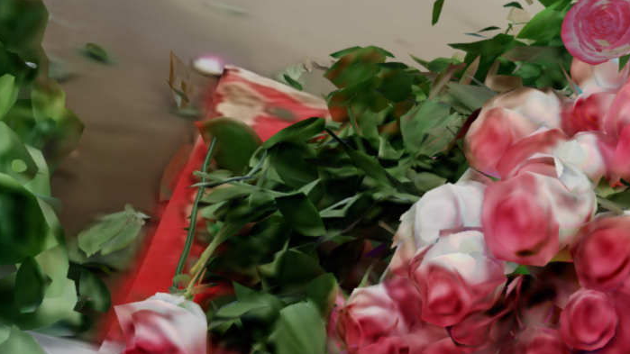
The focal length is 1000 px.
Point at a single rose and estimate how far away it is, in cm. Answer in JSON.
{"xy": [150, 331], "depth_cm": 51.6}
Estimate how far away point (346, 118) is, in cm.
78.8
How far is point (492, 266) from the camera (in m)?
0.50
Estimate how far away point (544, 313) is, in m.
0.51
